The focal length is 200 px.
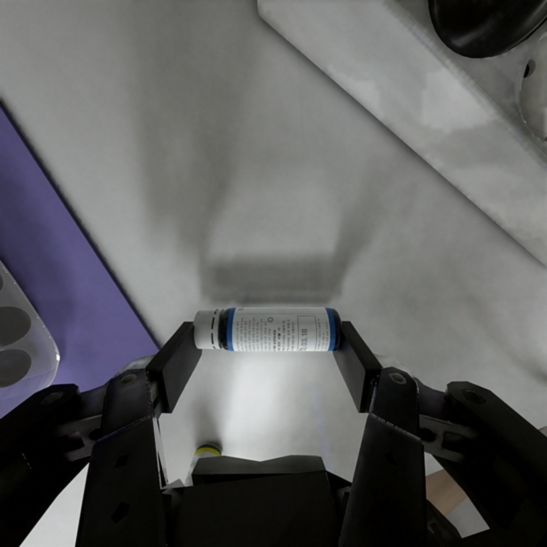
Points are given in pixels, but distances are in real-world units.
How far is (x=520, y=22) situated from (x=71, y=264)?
210 mm

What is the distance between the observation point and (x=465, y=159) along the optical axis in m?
0.089

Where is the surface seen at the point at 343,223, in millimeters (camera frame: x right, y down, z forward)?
(41, -29, 117)

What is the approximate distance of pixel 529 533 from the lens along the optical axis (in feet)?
0.144

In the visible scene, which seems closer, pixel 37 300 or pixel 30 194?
pixel 30 194

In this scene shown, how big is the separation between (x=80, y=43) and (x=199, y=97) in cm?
5.7

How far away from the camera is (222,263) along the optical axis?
4.90 inches

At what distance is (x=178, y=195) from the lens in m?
0.113

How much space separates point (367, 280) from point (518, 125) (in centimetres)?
8.4

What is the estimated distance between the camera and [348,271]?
0.126 m

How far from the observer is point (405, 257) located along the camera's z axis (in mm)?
123

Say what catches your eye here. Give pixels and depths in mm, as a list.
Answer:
- white bottle (275, 330): 102 mm

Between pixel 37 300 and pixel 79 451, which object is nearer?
pixel 79 451

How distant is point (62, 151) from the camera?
0.348ft

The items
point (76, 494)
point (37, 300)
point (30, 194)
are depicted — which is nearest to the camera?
point (30, 194)

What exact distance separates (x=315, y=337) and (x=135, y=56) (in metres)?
0.160

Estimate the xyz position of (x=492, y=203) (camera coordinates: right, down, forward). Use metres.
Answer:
(0.112, -0.036, 0.103)

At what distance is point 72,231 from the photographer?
0.380 ft
